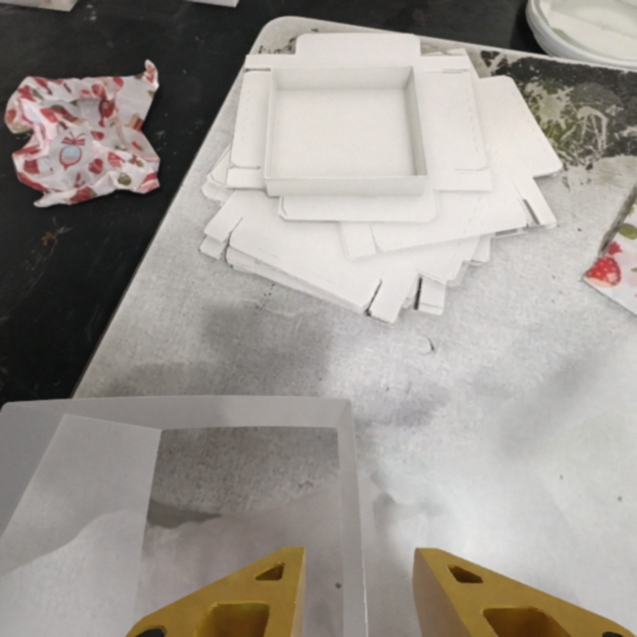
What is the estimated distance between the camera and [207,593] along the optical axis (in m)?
0.064

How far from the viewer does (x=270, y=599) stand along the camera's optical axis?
0.062 metres

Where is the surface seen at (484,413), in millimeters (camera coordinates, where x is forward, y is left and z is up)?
(190, -90, -51)

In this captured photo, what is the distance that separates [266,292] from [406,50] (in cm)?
23.5

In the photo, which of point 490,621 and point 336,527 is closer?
point 490,621

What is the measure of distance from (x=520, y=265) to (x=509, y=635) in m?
0.207

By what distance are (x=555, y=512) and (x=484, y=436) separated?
0.046 metres

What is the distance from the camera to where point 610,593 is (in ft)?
0.527

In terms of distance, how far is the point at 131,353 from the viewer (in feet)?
0.673

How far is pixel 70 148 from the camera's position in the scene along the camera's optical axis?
28.0cm

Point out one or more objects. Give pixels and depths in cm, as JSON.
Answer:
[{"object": "white cardboard box", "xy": [345, 106], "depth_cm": 26.0}, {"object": "crumpled festive tissue", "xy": [91, 150], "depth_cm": 27.8}, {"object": "flat white cardboard", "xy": [320, 251], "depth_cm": 22.2}]

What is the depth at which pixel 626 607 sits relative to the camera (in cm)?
15.9

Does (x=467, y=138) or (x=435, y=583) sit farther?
(x=467, y=138)

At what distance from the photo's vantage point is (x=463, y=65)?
0.907ft

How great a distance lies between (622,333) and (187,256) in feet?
0.882

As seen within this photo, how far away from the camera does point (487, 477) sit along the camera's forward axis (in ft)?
0.587

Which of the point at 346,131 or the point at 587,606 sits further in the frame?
the point at 346,131

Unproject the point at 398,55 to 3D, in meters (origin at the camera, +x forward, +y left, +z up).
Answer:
(0.282, -0.064, 0.211)
